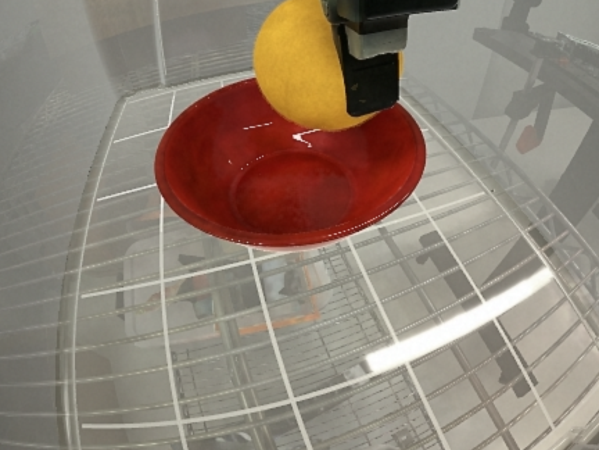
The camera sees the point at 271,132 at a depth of 23.6 centimeters.
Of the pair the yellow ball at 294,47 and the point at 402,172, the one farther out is the point at 402,172.
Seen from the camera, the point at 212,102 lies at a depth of 20.6 centimeters.
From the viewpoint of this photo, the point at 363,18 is 5.9 centimeters away.
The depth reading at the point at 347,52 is 8.8 centimeters.
